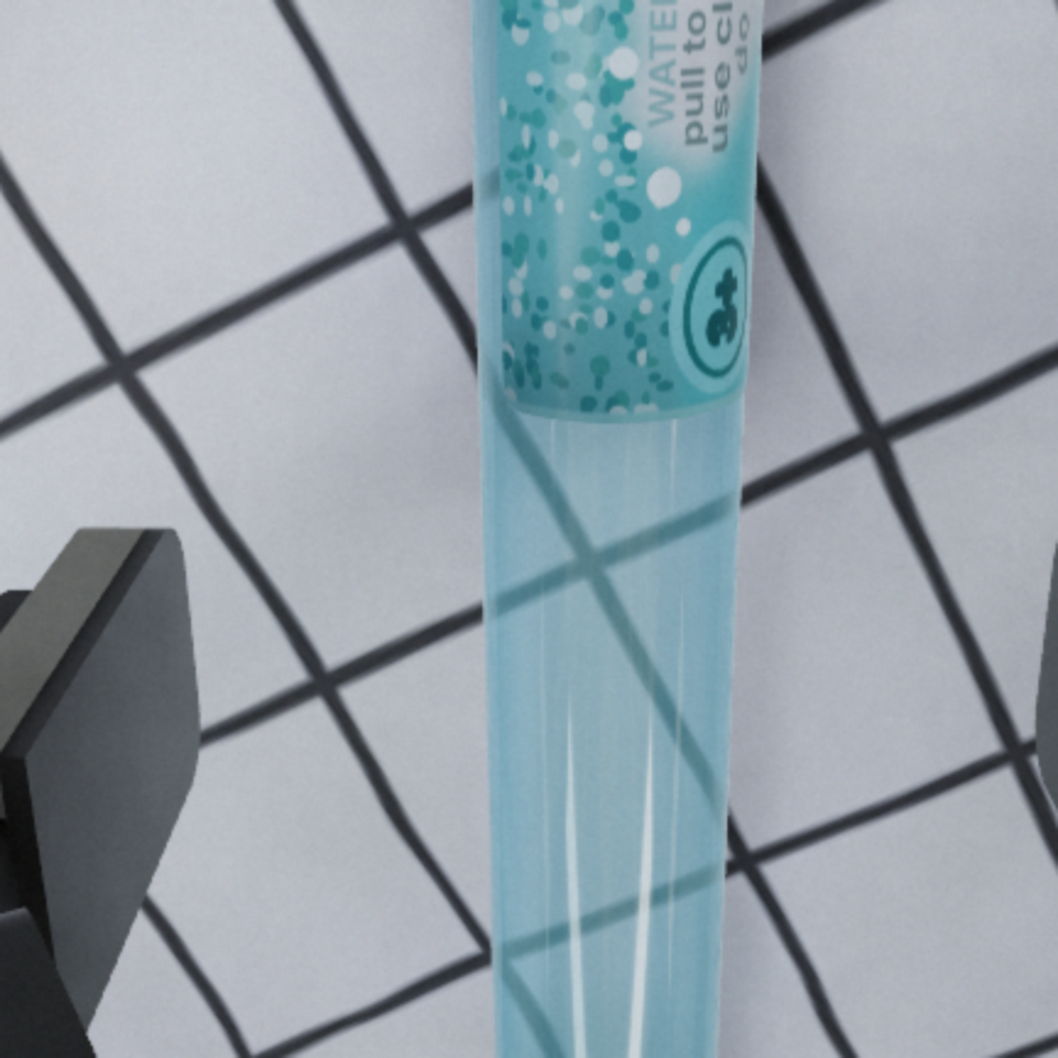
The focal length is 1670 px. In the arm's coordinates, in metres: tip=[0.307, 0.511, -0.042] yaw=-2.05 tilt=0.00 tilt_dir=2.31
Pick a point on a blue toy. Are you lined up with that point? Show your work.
Blue toy: at (642, 356)
Spot straight below the gripper: (611, 464)
Gap right in the picture ≈ 0.003 m
Gap up in the picture ≈ 0.012 m
Picture right, in the arm's axes = (cos(yaw), sin(yaw)) = (cos(-2.05), sin(-2.05)) = (-0.461, -0.887)
Picture up, in the arm's axes = (-sin(yaw), cos(yaw)) = (0.887, -0.461)
Move = gap right × picture right + gap up × picture up = 0.003 × (-0.461, -0.887) + 0.012 × (0.887, -0.461) = (0.009, -0.008) m
New position = tip + move = (0.307, 0.511) + (0.009, -0.008) = (0.316, 0.503) m
Distance to move = √(0.009² + (-0.008)²) = 0.012 m
Lined up (within 0.02 m)? 0.012 < 0.02, so yes
